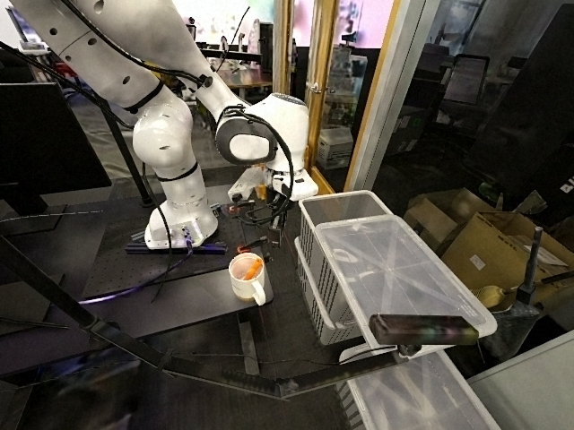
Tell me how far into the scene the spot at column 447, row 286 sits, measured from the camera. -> 33.5 inches.
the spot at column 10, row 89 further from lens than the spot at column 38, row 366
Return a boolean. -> True
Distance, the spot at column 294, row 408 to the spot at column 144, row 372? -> 29.2 inches.
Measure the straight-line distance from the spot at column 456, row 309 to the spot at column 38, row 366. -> 45.6 inches.
